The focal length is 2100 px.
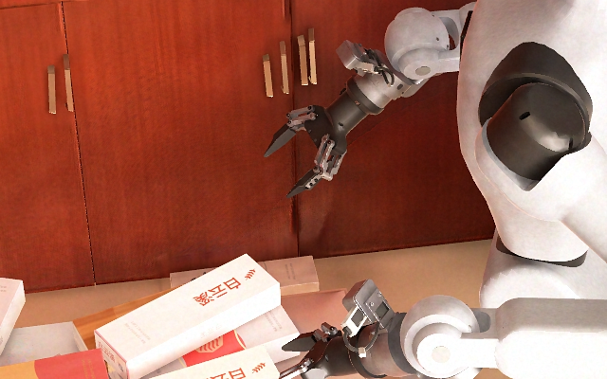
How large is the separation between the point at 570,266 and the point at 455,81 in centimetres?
107.6

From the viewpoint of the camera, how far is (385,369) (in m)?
2.51

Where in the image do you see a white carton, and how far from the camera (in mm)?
[170, 314], 3191 mm

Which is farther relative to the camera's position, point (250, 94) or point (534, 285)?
point (250, 94)

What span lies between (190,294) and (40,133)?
693 mm

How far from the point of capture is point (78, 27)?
3.66 m

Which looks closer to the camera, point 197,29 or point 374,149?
point 197,29

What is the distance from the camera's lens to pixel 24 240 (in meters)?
3.94

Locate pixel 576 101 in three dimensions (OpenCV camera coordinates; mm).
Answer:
(324, -104, 2495)

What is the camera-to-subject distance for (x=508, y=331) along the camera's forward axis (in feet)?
7.98

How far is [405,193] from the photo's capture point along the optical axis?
401.5 cm

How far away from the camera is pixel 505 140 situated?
2.46 metres

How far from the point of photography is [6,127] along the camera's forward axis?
3771 millimetres

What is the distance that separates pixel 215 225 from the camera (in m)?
3.99

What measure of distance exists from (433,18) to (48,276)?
1240 mm

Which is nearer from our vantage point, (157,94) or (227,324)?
(227,324)

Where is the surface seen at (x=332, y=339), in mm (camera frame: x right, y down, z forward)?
(36, 185, 2589)

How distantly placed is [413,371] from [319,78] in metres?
1.36
